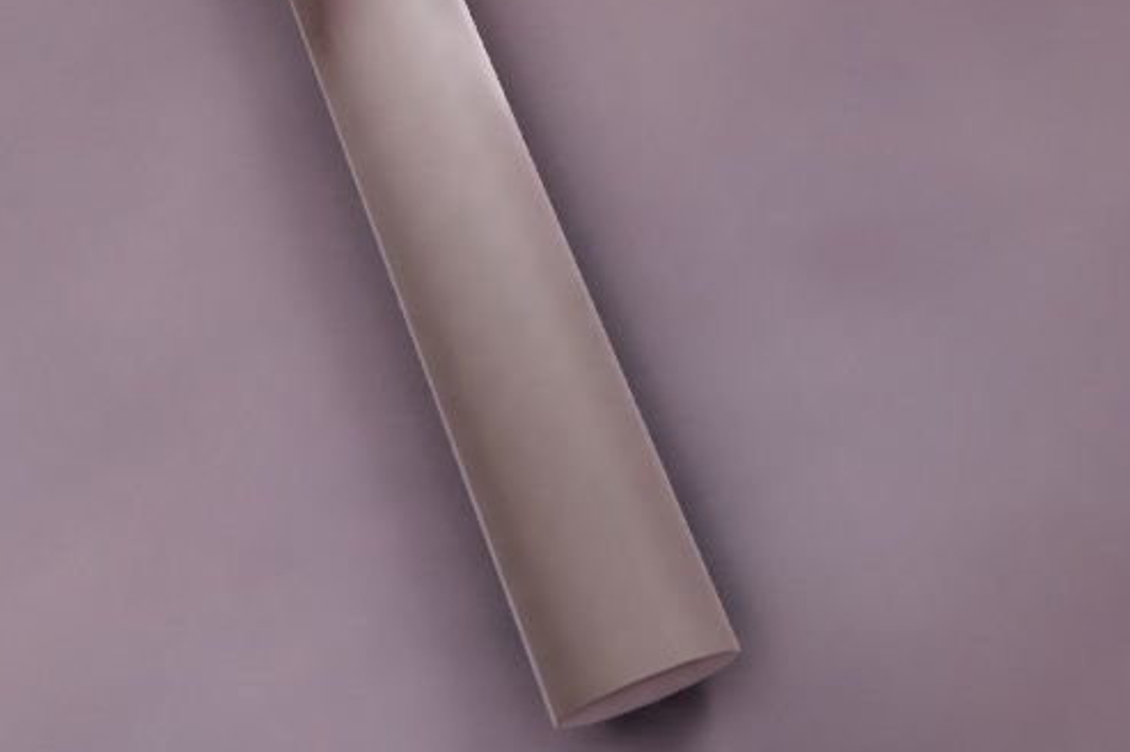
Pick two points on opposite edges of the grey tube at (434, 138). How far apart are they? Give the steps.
Actual size ≈ 2.5 cm
Opposite edges: (351, 169), (511, 110)
Size in the image = sqrt((511 - 351)^2 + (169 - 110)^2) = 171 px
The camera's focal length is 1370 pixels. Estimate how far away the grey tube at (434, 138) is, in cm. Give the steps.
Depth = focal length * actual size / size in the image = 1370 * 2.5 / 171 = 20.0 cm
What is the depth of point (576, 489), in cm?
17.3
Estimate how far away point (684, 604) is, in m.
0.170
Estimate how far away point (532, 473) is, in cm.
17.5
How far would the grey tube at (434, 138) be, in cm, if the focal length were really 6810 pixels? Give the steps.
Depth = focal length * actual size / size in the image = 6810 * 2.5 / 171 = 99.6 cm
